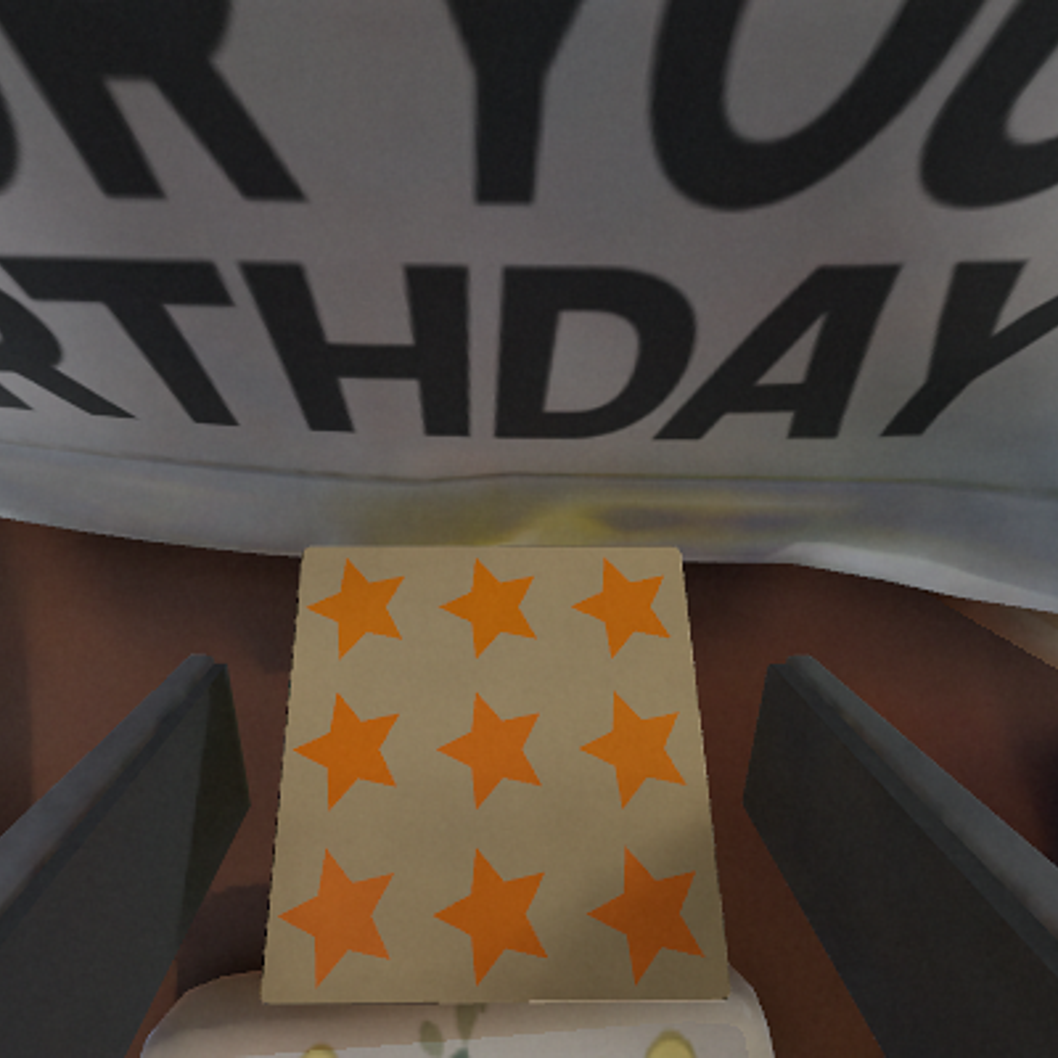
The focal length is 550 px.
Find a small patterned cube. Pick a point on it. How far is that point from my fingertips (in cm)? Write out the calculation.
Where the fingertips would meet: pixel (499, 737), depth ≈ 9.0 cm
Small patterned cube: pixel (429, 760), depth ≈ 7.0 cm
Ahead = object depth - fingertip depth = 7.0 - 9.0 = -2.0 cm
Right of the fingertips ≈ -1.0 cm
Down from the fingertips ≈ -0.4 cm
Total distance = sqrt(ahead^2 + right^2 + down^2) = sqrt((-2.0)^2 + (-1.0)^2 + (-0.4)^2) = 2.3 cm
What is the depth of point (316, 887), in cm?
6.6
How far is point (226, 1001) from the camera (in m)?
0.10
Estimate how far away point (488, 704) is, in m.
0.07
